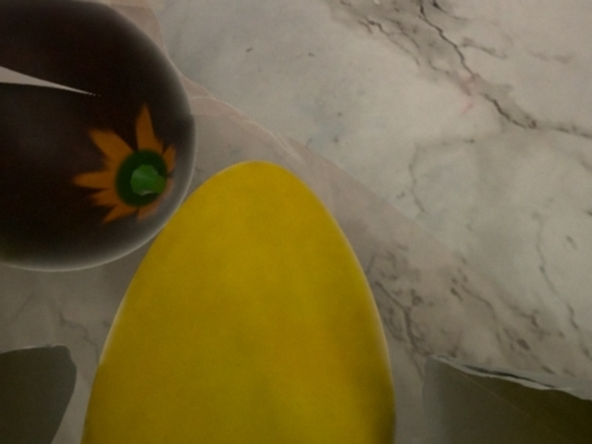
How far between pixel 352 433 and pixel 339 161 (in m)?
0.098

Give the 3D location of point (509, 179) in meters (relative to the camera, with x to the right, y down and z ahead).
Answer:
(0.064, -0.013, 0.157)

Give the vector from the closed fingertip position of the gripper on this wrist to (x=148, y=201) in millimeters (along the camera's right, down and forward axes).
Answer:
(-23, -33, 13)

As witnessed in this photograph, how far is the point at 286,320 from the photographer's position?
0.304ft

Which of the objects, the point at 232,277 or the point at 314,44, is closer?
the point at 232,277

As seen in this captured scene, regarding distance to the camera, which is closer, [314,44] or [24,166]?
[24,166]

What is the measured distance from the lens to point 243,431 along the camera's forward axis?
0.085 metres

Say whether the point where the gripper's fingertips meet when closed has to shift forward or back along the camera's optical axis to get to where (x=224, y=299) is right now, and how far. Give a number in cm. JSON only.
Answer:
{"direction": "back", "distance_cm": 1.9}

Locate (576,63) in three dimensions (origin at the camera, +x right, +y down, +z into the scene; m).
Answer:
(0.089, -0.050, 0.166)

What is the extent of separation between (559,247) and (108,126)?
122 mm

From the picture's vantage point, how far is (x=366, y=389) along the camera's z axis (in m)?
0.096

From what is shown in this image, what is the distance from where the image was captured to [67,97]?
0.367 feet

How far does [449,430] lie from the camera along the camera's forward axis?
0.333 feet

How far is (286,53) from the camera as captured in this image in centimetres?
19.2

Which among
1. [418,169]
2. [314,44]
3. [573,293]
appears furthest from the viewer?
[314,44]

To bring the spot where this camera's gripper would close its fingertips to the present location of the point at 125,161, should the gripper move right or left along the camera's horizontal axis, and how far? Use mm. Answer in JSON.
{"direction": "left", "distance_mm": 26}

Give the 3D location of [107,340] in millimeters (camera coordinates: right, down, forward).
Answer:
(-38, 24, 106)

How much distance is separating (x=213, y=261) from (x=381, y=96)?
103 mm

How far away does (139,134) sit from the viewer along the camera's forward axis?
12.0cm

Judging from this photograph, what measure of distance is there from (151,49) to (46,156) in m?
0.040

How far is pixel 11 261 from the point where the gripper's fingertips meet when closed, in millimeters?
63

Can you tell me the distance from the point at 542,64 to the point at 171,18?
0.139 m

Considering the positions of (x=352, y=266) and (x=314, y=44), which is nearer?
(x=352, y=266)

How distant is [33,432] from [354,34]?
0.156 m

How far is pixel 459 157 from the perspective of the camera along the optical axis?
0.163 m

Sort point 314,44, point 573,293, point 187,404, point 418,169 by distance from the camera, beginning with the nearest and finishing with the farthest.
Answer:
1. point 187,404
2. point 573,293
3. point 418,169
4. point 314,44

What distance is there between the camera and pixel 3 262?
0.131 metres
